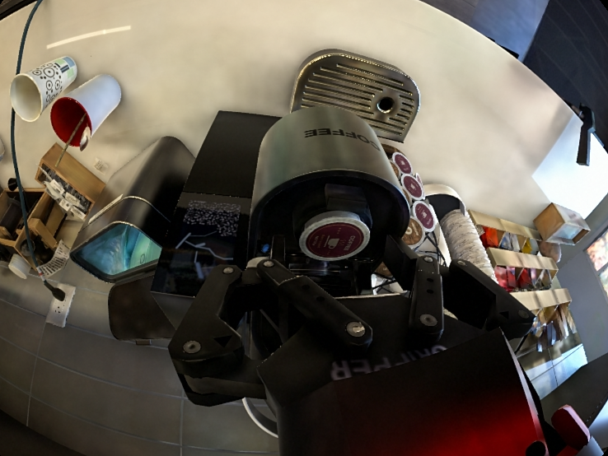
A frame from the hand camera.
[request] Distance of the coffee pod @ (320,239) from the lens?
[reply] 0.179 m
[request] Which is closer to the camera if you compare the long box @ (554,223) and the paper cup @ (43,95)?
[reply] The paper cup
[request] Camera distance of point (118,220)?
[reply] 0.285 m
[request] Point (246,369) vs point (208,115): is the first one nearer the camera?
[reply] Yes
[request] What is the distance between the camera and point (516,85)?
[reply] 0.337 m
[request] closer to camera: point (231,309) or point (262,372)?
[reply] Point (262,372)
